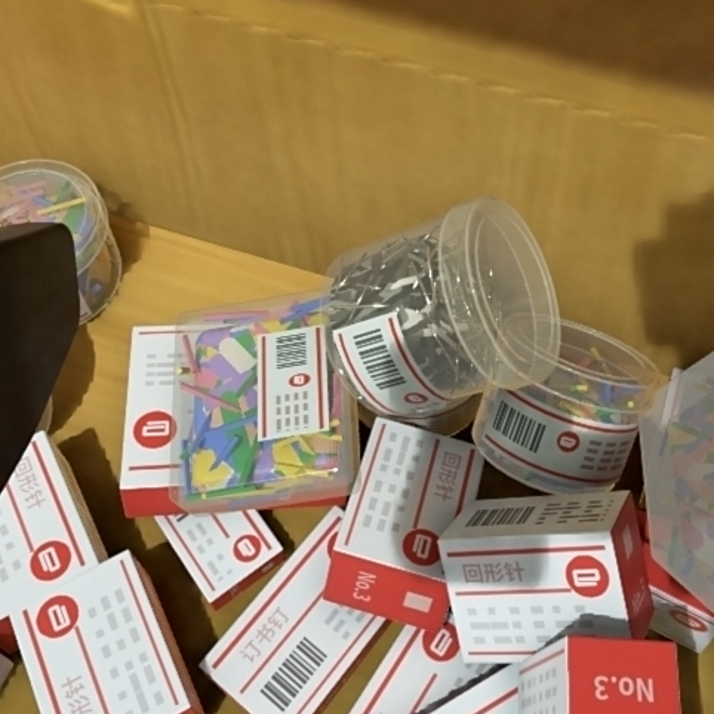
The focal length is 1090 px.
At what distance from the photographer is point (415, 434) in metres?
0.365

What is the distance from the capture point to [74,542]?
360 mm

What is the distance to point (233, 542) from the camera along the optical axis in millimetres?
374

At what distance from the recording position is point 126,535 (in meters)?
0.390

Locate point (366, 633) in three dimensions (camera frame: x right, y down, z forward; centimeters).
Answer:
(0.4, 8.5, 35.7)

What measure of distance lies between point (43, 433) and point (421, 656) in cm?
14.2

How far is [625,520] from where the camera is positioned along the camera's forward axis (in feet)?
1.041

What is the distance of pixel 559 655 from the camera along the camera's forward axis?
0.288 meters

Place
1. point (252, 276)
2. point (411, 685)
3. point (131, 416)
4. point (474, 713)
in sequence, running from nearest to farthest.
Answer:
point (474, 713) → point (411, 685) → point (131, 416) → point (252, 276)

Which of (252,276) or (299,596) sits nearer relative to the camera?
(299,596)

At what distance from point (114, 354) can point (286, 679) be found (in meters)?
0.139

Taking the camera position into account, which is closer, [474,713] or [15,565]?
[474,713]

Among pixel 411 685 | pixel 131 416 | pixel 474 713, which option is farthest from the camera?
pixel 131 416

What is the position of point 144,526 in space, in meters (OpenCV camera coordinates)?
(-0.071, 0.056, 0.391)

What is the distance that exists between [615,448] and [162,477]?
5.66 inches

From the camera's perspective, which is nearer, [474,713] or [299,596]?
[474,713]

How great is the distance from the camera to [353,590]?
1.139 feet

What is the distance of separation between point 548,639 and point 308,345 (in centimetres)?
11.1

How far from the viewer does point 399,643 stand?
355 mm

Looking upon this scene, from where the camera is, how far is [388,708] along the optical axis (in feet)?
1.137

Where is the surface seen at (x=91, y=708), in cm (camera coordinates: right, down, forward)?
(-7.4, 9.8, 33.7)

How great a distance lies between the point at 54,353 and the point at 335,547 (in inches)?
9.39
